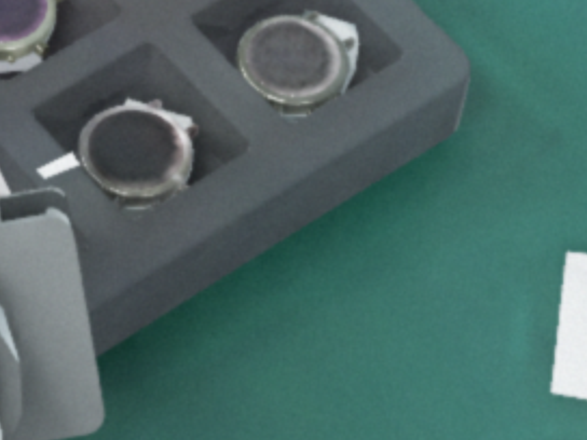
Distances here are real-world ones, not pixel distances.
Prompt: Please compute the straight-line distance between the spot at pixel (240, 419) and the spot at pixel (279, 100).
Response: 0.12 m

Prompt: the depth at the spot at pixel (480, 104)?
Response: 1.53 m

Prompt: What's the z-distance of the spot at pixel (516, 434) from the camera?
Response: 1.46 m

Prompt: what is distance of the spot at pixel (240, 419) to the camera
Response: 1.45 m

